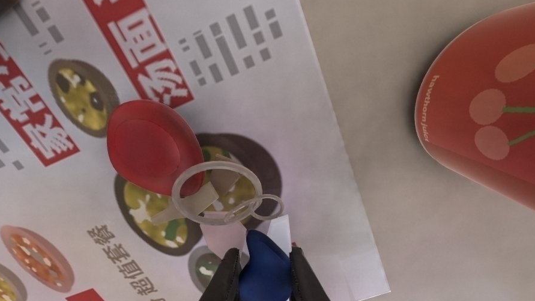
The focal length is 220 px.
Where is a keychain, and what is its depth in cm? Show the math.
Location: (157, 165)
Edge pixels: (112, 111), (291, 283)
Apparent span = √((291 − 112)² + (283 − 111)²) = 248 px
Real span ≈ 8.7 cm
Distance from the camera = focal length × real span ÷ apparent span = 220 × 8.7 ÷ 248 = 7.7 cm
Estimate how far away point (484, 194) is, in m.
0.111
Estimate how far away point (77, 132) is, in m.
0.098
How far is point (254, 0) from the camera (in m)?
0.082
